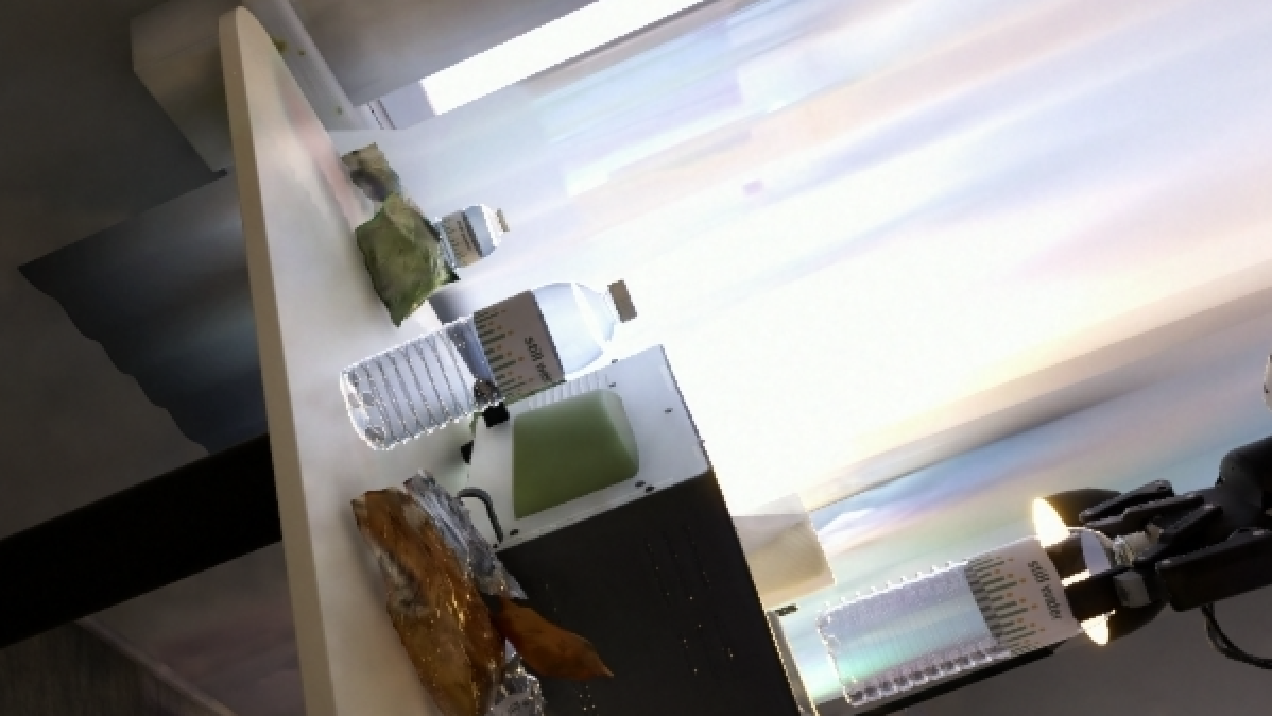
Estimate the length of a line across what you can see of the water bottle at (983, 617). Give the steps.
Physical size ≈ 6.0 cm
Edges: (965, 559), (997, 658)
Size in pixels = sqrt((997 - 965)^2 + (658 - 559)^2) = 104 px
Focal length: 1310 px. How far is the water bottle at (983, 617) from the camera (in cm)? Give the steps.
Depth = focal length * physical size / size in pixels = 1310 * 6.0 / 104 = 75.6 cm
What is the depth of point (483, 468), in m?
1.05
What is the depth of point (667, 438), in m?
0.93
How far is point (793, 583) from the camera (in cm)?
143.3
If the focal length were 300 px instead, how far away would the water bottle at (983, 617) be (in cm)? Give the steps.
Depth = focal length * physical size / size in pixels = 300 * 6.0 / 104 = 17.3 cm
